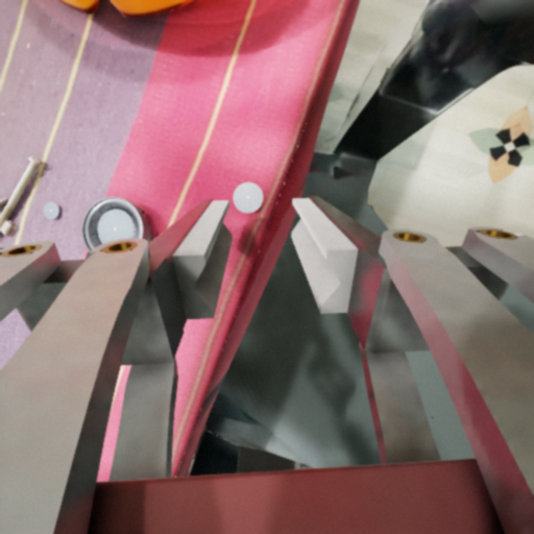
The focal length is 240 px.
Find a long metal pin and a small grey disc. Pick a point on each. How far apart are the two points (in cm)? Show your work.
Long metal pin: at (14, 198), depth ~ 14.1 cm
Small grey disc: at (249, 201), depth ~ 12.9 cm
Difference across the image ~ 14.0 cm
Depth difference = 14.1 - 12.9 = 1.2 cm
Straight-line distance = sqrt(difference across the image**2 + depth difference**2) = sqrt(14.0**2 + 1.2**2) = 14.1 cm
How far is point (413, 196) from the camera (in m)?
0.727
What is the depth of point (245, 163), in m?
0.130
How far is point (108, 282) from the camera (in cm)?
3.4
